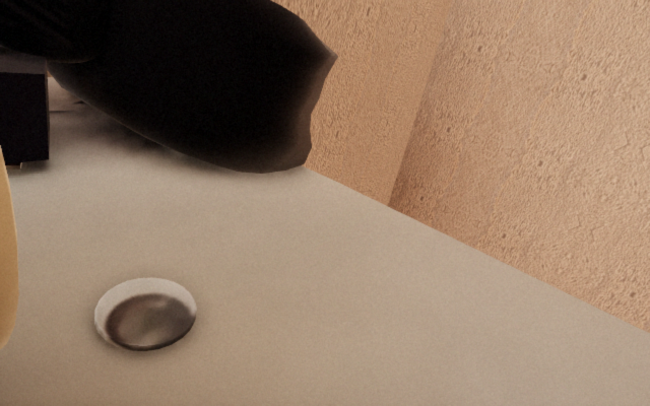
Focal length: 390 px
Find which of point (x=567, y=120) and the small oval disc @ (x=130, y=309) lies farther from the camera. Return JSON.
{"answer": "point (x=567, y=120)"}

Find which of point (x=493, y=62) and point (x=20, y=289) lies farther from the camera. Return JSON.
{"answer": "point (x=493, y=62)"}

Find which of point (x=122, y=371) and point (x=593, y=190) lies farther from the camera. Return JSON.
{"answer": "point (x=593, y=190)"}

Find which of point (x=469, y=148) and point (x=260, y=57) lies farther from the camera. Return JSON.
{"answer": "point (x=469, y=148)"}

